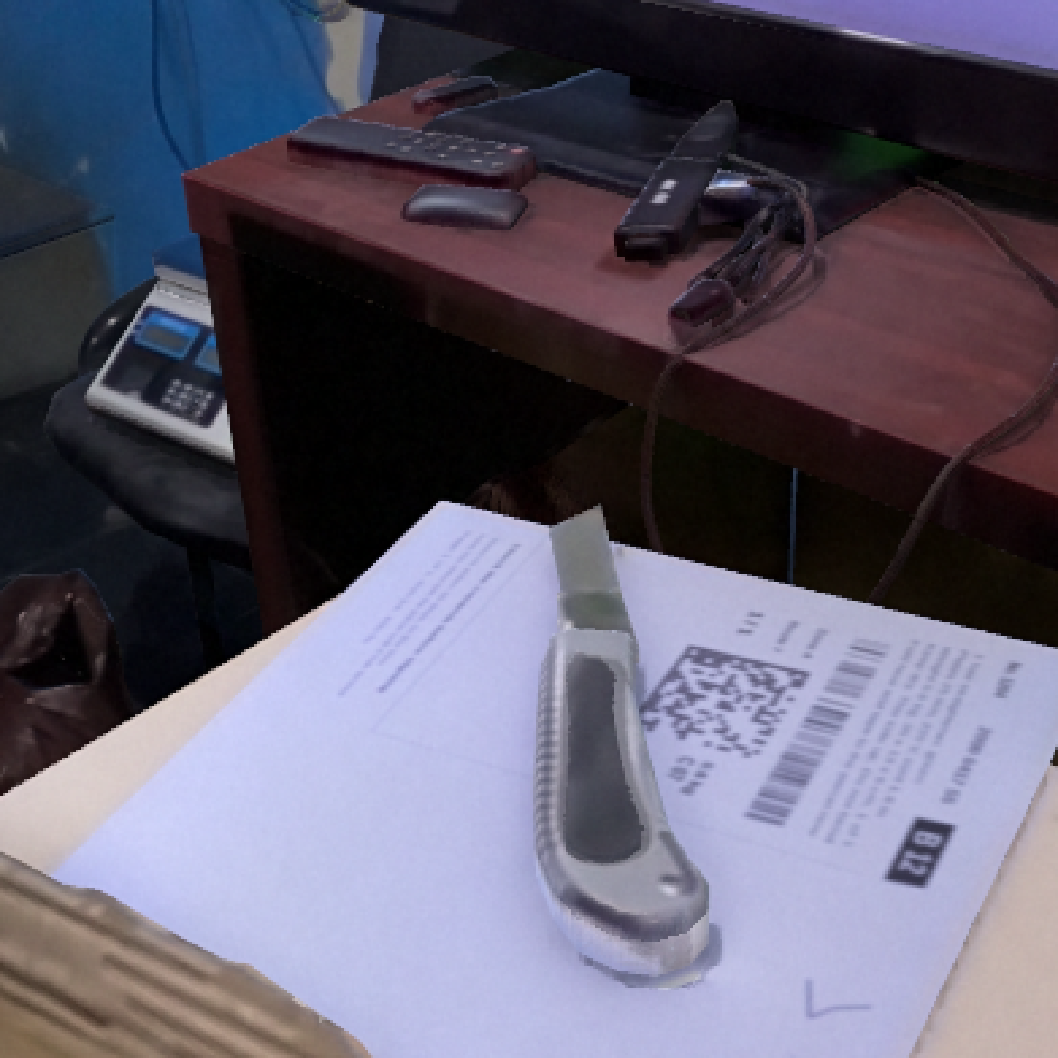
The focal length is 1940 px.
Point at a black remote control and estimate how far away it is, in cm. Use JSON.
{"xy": [334, 147], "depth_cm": 98.5}
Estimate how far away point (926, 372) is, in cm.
77.3
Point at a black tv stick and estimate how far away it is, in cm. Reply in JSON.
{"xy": [677, 215], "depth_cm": 87.3}
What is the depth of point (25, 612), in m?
1.447
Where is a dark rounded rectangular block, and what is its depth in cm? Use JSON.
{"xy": [447, 212], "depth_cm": 92.0}
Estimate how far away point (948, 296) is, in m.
0.829
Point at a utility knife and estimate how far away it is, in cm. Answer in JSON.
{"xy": [596, 902], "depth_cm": 44.4}
